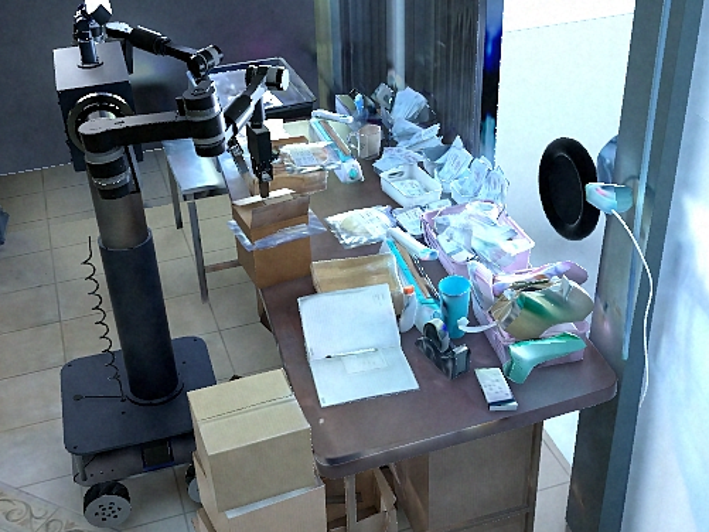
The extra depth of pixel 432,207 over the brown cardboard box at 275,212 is 1.5 ft.
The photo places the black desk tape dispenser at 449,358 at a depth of 7.5 ft.
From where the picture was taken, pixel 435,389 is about 7.5 ft away.
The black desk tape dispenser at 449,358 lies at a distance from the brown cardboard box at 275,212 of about 2.1 ft.
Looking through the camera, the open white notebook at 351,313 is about 8.0 ft away.
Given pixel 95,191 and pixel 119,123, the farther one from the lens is pixel 95,191.
